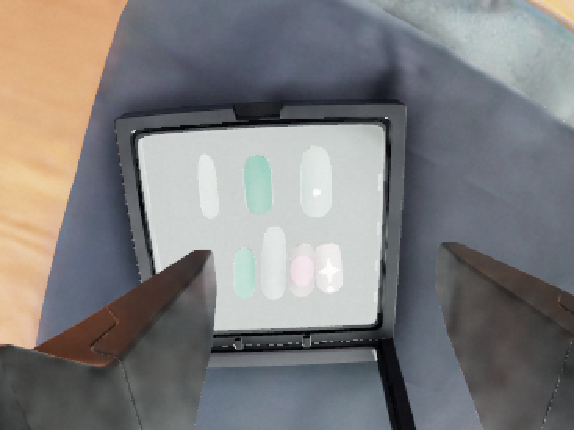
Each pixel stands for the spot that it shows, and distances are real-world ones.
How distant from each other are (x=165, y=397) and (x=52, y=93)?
0.426 feet

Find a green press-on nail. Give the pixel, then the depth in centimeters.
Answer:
(260, 172), 16.1 centimeters

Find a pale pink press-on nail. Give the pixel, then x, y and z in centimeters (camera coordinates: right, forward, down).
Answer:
(326, 265), at (1.3, 17.4, 1.7)

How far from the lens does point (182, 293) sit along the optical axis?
0.083m

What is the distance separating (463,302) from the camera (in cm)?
9.3

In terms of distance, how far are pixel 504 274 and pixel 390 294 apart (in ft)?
0.322

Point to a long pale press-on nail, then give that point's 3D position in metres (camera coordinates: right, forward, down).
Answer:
(271, 246), at (-0.005, 0.171, 0.011)

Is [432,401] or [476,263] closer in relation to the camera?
[476,263]

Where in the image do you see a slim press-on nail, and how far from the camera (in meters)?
(205, 185), 0.163 meters

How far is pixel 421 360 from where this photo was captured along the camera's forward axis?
0.206m

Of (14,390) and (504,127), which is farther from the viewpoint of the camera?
(504,127)

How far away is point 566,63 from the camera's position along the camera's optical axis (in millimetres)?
159

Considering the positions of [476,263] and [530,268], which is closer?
[476,263]

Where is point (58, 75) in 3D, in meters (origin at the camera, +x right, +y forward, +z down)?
(-0.078, 0.160, -0.049)

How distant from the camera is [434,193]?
0.584ft

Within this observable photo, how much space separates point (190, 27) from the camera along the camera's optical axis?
0.156 m

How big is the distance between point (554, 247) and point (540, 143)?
4.5 cm

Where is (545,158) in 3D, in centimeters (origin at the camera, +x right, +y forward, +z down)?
(9.5, 17.3, -2.3)

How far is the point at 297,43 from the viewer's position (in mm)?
159

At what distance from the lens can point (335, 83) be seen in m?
0.164

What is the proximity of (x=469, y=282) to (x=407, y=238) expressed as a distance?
9.5 cm
